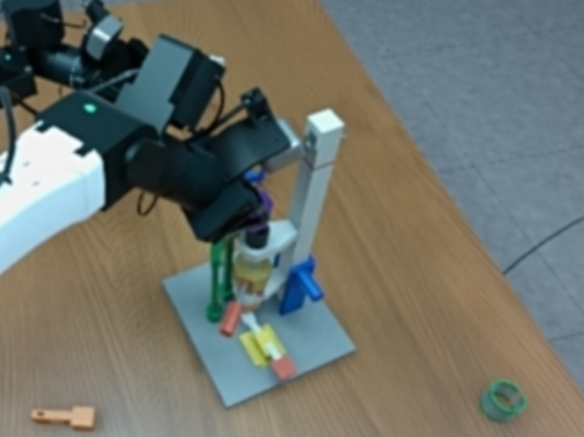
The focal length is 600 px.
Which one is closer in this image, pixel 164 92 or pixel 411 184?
pixel 164 92

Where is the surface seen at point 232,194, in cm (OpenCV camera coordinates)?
(-5.7, -2.2, 54.8)

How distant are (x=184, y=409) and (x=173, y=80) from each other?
46.3 cm

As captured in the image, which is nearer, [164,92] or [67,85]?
[164,92]

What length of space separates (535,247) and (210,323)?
54.55 inches

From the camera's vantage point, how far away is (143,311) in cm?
82.6

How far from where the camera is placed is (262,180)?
990mm

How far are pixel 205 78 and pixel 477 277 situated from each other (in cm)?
60.2

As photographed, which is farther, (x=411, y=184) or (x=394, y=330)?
(x=411, y=184)

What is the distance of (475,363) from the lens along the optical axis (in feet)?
2.830

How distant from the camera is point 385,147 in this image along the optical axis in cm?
109.0

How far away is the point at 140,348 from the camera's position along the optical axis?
31.17 inches

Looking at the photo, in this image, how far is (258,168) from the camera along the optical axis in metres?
0.957

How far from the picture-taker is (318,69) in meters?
1.202

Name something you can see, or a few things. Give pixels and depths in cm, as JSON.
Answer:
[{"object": "long grey beam", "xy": [316, 138], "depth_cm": 61.3}]

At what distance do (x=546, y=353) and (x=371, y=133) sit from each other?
43.3 centimetres

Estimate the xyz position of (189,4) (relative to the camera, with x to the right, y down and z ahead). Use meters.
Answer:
(-0.230, -0.481, 1.298)

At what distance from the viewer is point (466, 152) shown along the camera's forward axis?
2.183m
